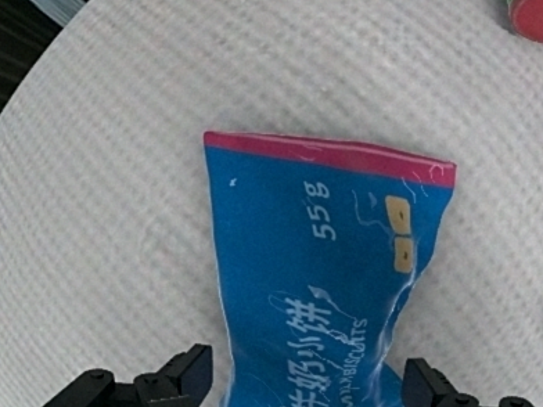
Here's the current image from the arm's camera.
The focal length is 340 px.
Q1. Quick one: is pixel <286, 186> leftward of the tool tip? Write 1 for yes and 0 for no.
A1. 1

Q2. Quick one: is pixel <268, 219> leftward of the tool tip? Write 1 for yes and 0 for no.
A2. 1

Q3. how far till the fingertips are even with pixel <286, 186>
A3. 0.9 centimetres along the approach axis.

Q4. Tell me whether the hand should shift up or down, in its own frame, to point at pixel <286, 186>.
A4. You'd move up.

